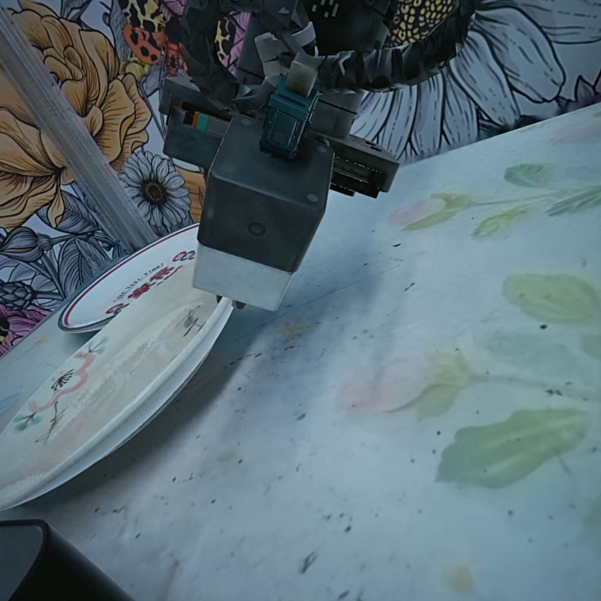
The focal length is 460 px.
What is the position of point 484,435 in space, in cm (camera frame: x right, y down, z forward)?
(6.5, 4.8, 16.2)

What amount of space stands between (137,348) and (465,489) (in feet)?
0.777

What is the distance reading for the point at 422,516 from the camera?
0.483 feet

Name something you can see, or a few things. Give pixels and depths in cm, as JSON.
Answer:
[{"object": "cream plate", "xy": [83, 409], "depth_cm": 27.9}]

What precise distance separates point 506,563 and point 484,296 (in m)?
0.130

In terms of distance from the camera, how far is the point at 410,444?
0.565ft

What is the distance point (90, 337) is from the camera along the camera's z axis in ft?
1.447

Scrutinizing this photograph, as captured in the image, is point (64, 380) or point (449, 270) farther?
point (64, 380)

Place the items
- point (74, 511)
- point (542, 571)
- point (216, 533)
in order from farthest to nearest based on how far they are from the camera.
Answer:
point (74, 511)
point (216, 533)
point (542, 571)

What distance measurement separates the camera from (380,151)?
0.206 metres

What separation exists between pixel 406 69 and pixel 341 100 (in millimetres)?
77

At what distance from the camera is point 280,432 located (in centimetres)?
21.0

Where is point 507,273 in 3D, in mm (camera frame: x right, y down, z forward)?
(106, -14, 233)

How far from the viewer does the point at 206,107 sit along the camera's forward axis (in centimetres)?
17.8

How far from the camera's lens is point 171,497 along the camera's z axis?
20.6cm

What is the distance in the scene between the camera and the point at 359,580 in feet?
0.457

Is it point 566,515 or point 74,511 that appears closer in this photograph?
point 566,515

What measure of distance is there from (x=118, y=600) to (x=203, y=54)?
0.153 metres
